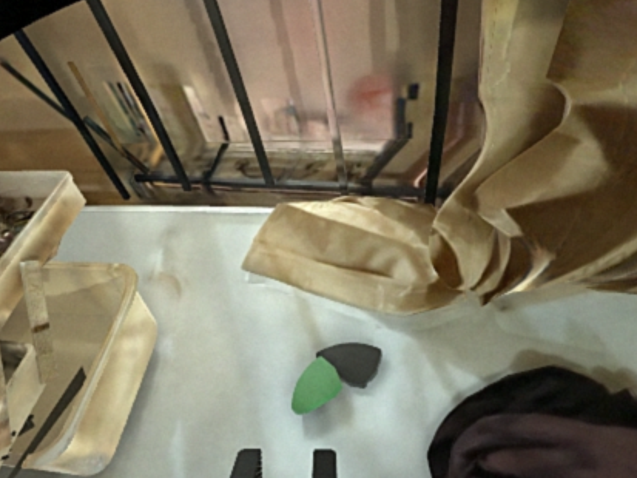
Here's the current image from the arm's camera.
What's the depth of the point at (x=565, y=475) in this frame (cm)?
around 30.2cm

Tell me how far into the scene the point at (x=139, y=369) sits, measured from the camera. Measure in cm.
around 45.6cm

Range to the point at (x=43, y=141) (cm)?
around 63.2cm

